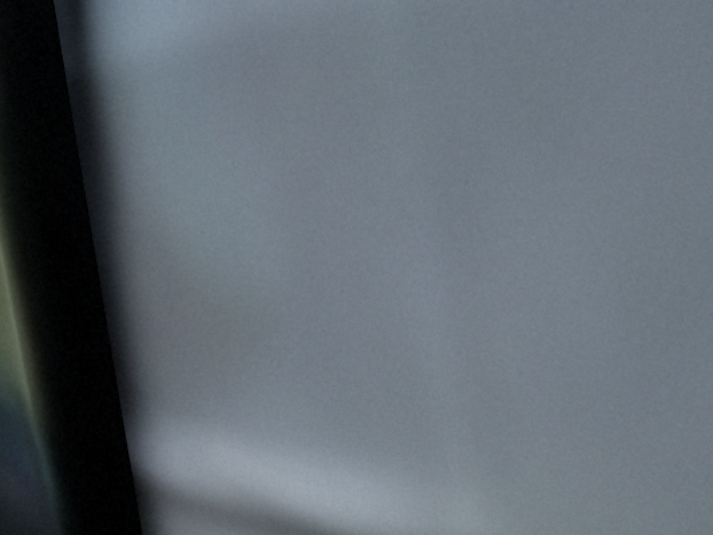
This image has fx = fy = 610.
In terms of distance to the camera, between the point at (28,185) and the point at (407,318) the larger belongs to the point at (28,185).
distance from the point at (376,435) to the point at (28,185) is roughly 187 millimeters
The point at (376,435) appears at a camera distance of 161 millimeters.
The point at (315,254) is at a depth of 162 millimeters.
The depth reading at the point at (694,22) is 102 millimeters.
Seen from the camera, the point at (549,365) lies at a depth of 130 millimeters.
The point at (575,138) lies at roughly 117 millimeters from the camera.
